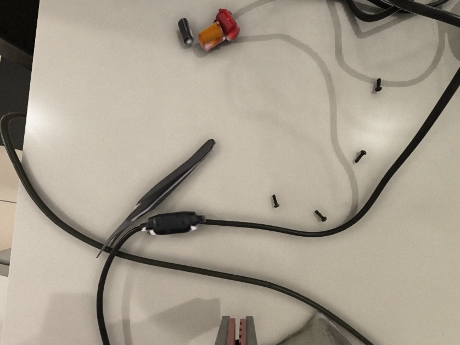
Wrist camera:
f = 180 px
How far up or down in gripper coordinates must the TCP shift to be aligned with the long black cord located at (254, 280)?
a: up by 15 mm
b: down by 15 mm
a: up by 15 mm
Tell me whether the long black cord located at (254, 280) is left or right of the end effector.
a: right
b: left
a: right
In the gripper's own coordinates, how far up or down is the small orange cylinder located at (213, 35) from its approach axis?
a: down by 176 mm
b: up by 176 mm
b: up by 176 mm
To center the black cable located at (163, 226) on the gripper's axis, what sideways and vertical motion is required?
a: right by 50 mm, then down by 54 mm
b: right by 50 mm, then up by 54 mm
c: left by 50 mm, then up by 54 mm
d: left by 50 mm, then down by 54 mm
c: left by 50 mm, then up by 54 mm
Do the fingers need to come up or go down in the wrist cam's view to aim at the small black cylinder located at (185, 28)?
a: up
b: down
a: up
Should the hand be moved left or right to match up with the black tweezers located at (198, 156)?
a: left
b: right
a: left
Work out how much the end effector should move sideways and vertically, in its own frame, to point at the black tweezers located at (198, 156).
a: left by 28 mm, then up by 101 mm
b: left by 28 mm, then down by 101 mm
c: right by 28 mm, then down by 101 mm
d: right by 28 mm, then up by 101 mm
a: left by 28 mm, then up by 101 mm
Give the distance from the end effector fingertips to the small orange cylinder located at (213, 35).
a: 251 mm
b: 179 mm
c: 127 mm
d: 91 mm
b: 179 mm
